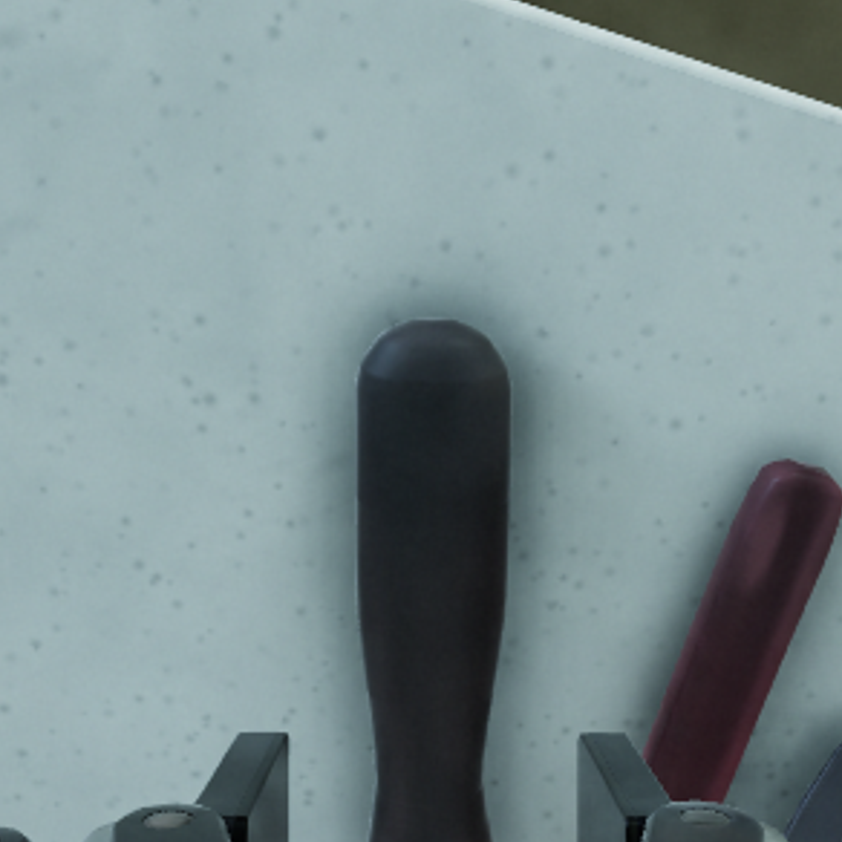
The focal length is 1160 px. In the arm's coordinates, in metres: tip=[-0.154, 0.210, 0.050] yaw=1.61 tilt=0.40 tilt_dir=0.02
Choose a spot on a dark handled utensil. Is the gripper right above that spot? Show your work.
Dark handled utensil: at (425, 433)
Where the gripper would land: (430, 589)
Gap right in the image ≈ -0.001 m
Gap up in the image ≈ 0.032 m
Image right, in the arm's axes = (cos(yaw), sin(yaw)) = (cos(1.61), sin(1.61)) = (-0.039, 0.999)
Image up, in the arm's axes = (-sin(yaw), cos(yaw)) = (-0.999, -0.039)
Move = gap right × image right + gap up × image up = -0.001 × (-0.039, 0.999) + 0.032 × (-0.999, -0.039) = (-0.032, -0.002) m
New position = tip + move = (-0.154, 0.210) + (-0.032, -0.002) = (-0.186, 0.208) m
Distance to move = √((-0.032)² + (-0.002)²) = 0.032 m
Lined up (within 0.02 m)? 0.032 ≥ 0.02, so no
